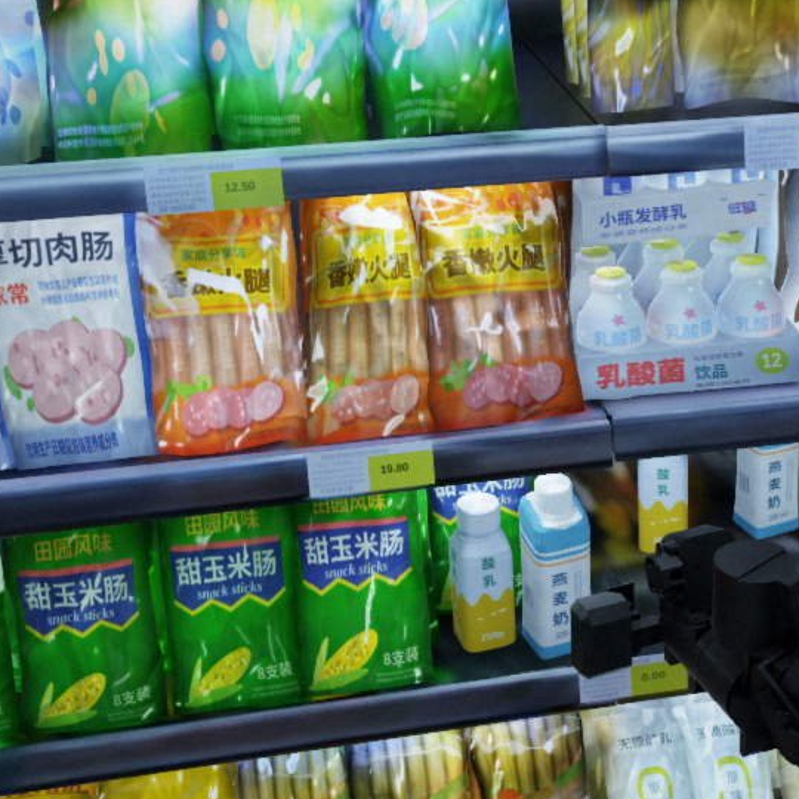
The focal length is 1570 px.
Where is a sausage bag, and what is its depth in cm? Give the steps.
Pixel: (376, 369)
Edges: (304, 321), (427, 314)
Apparent size = sqrt((427 - 304)**2 + (321 - 314)**2) = 123 px
True size ~ 9.3 cm
Depth = focal length * true size / apparent size = 1570 * 9.3 / 123 = 118.7 cm
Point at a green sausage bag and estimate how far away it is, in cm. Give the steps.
Pixel: (379, 537)
Edges: (296, 599), (425, 588)
Apparent size = sqrt((425 - 296)**2 + (599 - 588)**2) = 129 px
True size ~ 10.5 cm
Depth = focal length * true size / apparent size = 1570 * 10.5 / 129 = 127.8 cm
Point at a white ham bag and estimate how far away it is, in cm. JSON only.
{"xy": [83, 410], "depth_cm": 116.3}
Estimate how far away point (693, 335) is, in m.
1.256
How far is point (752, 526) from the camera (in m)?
1.509
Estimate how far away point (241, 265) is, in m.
1.192
